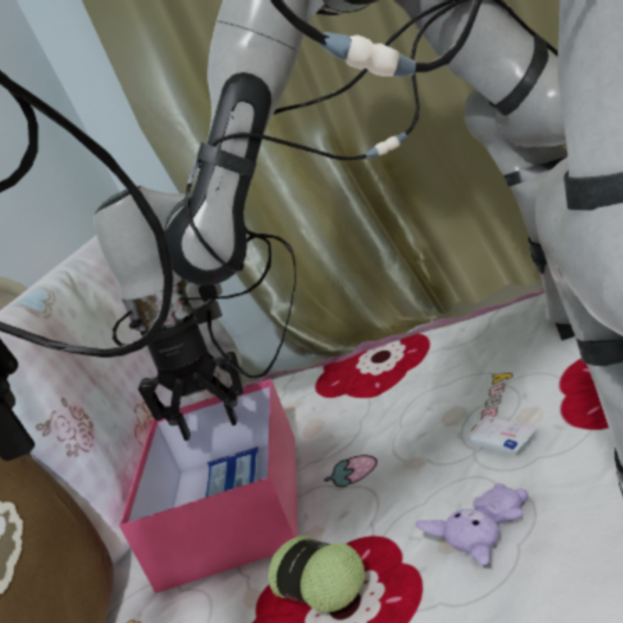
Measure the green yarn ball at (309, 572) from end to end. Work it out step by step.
Actual size ≈ 11.2 cm
Edges: (269, 565), (362, 583)
Size in the image = sqrt((362 - 269)^2 + (583 - 565)^2) = 95 px
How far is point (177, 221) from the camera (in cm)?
91.7
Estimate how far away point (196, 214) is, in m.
0.915
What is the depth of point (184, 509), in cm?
94.7
